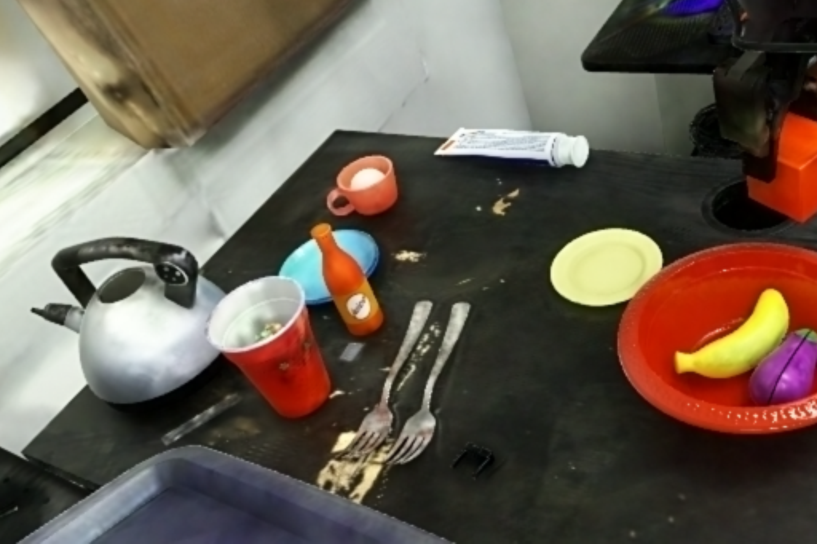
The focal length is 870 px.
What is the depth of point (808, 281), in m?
0.62
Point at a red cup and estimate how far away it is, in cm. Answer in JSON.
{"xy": [233, 315], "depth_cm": 68.9}
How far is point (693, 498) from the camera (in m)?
0.56
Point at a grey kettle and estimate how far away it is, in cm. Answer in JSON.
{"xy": [158, 305], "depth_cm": 73.0}
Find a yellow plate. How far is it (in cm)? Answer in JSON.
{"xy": [611, 279], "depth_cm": 73.1}
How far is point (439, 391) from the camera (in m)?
0.69
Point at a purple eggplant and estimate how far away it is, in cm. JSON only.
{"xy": [773, 374], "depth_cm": 56.7}
